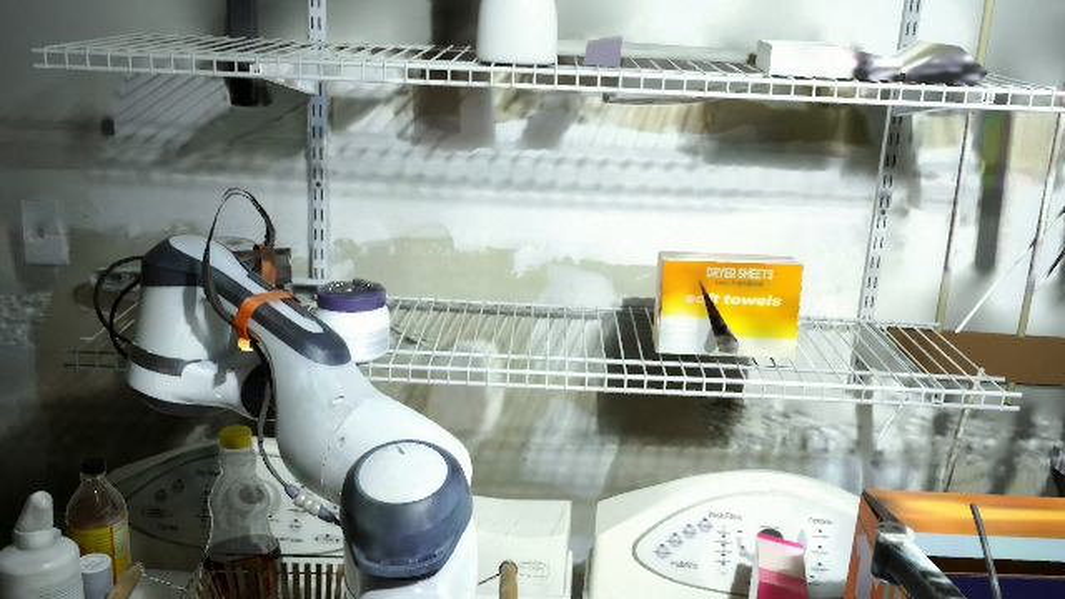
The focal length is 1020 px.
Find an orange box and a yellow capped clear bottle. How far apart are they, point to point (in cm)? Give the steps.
Orange box: pixel (731, 292), depth ≈ 131.6 cm
Yellow capped clear bottle: pixel (240, 529), depth ≈ 126.3 cm
Difference across the image ≈ 68.5 cm
Depth difference = 131.6 − 126.3 = 5.3 cm
Distance = √(difference across the image² + depth difference²) = √(68.5² + 5.3²) = 68.7 cm
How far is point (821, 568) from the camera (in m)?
1.338
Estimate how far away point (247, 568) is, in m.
1.252
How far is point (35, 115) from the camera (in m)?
1.547
